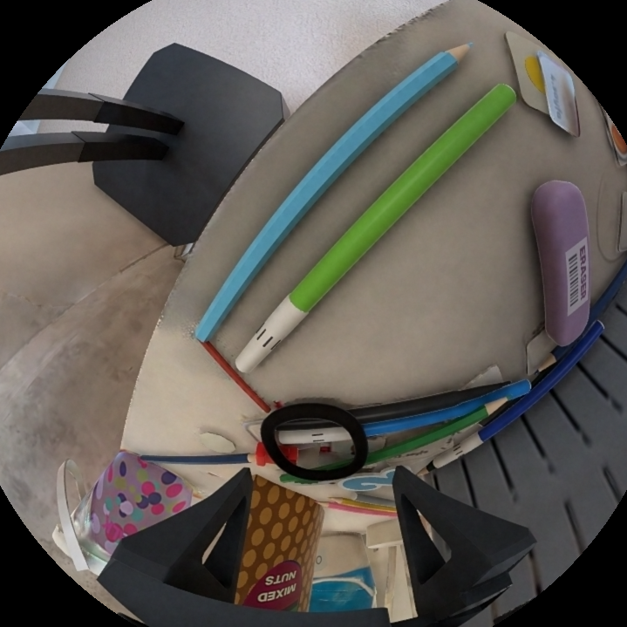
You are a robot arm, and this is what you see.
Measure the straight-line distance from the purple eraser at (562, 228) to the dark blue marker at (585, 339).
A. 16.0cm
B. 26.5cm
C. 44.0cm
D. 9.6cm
D
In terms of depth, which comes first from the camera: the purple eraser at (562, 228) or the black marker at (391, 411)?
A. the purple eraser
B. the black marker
A
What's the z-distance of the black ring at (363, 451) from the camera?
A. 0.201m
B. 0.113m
B
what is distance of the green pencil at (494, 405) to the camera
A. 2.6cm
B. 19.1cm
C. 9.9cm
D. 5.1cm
C
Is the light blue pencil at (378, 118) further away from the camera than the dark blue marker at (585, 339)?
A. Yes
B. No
B
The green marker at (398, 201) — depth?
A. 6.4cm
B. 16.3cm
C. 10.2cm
A
